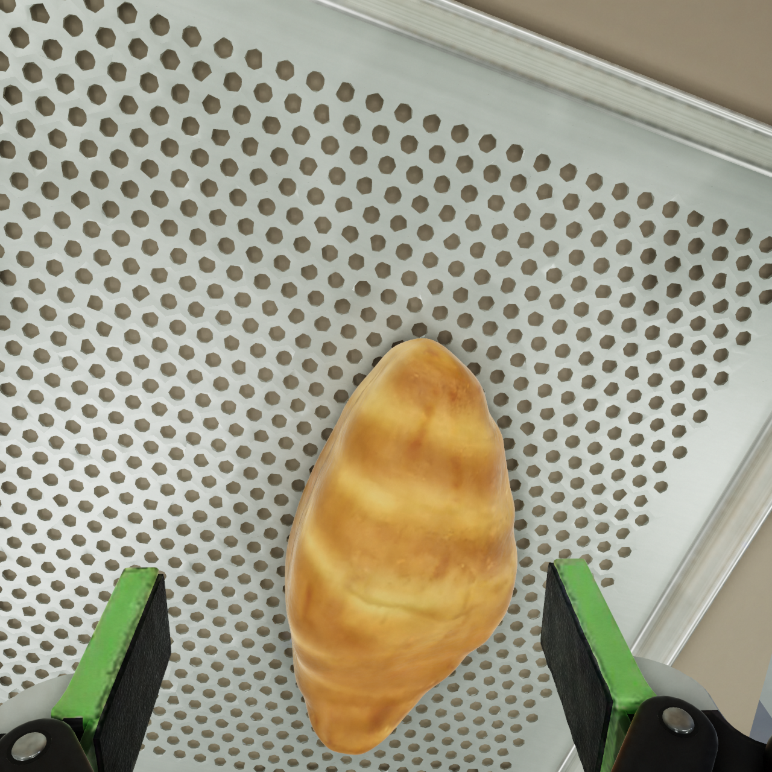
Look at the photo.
Q1. vertical offset, wrist-cam image, gripper line to the silver perforated metal tray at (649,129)
Report lengths in centimeters.
A1. Up 9.4 cm

Q2. Can you confirm the jaws are lined up with the brown bread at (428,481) to within 4.9 cm?
A2. Yes

Q3. In this wrist-cam shot, is the spot at (759,553) right of the fingers?
A3. Yes

Q4. Please report the left/right offset of the silver perforated metal tray from the gripper. Report lengths in centimeters.
A4. Right 8.3 cm

Q5. my fingertips and the spot at (278,237), less than 17 cm apart?
A5. Yes

Q6. Vertically, in the tool's frame, how far is it from the tool tip's line to the spot at (364,643)? Report lengths in centimeters.
A6. Down 4.7 cm

